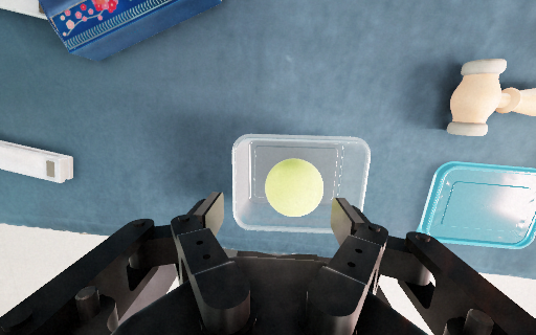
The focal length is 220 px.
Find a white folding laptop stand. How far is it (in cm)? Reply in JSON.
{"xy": [13, 155], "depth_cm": 26.5}
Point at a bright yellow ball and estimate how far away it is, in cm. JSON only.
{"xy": [284, 186], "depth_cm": 21.7}
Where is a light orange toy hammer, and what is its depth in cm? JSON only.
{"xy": [476, 96], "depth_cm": 21.5}
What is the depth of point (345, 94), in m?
0.25
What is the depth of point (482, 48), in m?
0.23
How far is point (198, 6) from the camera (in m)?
0.22
